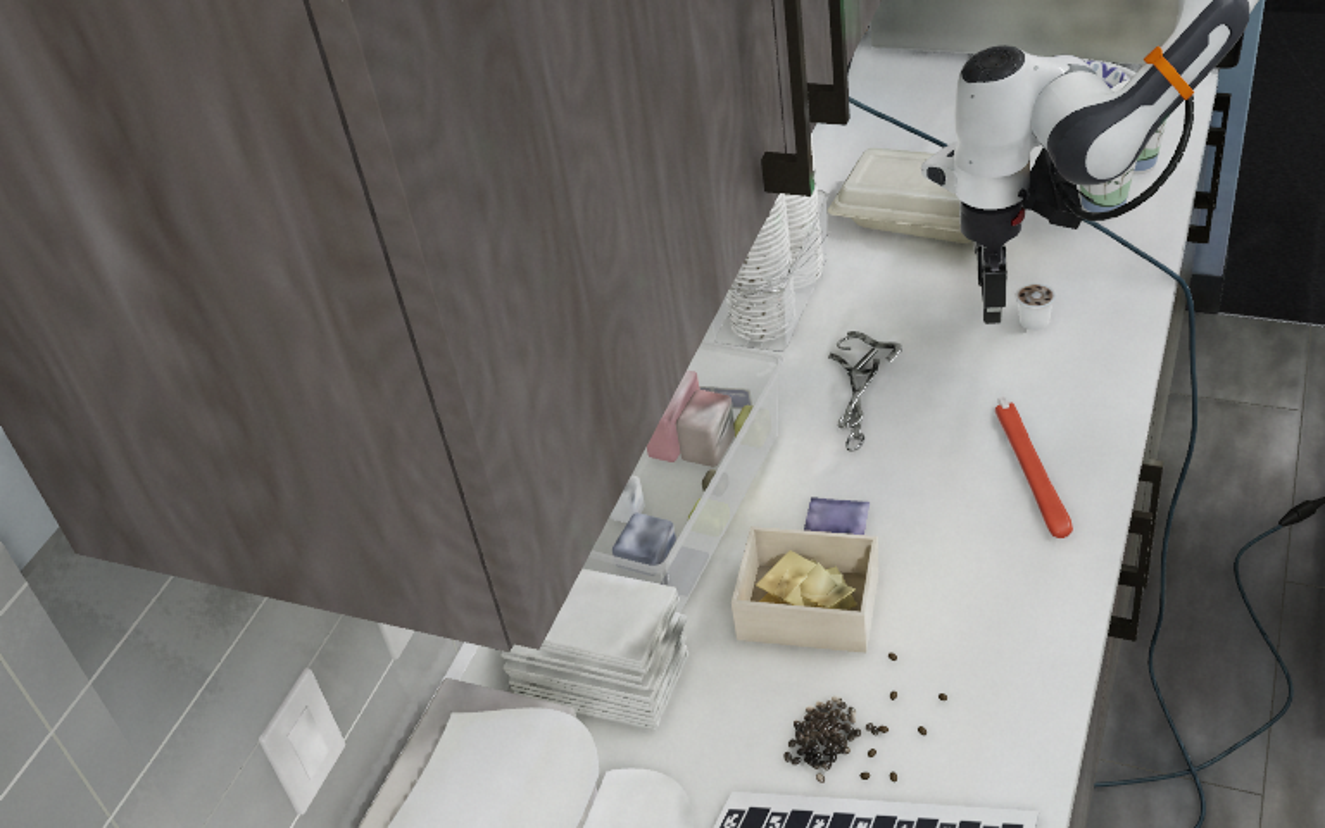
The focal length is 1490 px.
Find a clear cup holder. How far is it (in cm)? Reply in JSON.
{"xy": [754, 323], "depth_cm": 194.8}
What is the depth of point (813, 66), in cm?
120.5
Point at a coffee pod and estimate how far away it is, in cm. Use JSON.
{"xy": [1036, 306], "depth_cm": 190.1}
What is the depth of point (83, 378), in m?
0.838
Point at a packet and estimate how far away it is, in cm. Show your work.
Location: (704, 440)
Edges: (698, 463), (712, 391)
Span in pixels = sqrt((712 - 698)**2 + (463 - 391)**2) = 73 px
Real span ~ 9.0 cm
Distance from the camera = focal length * real span / span in pixels = 1490 * 9.0 / 73 = 183.7 cm
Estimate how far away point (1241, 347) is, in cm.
311.0
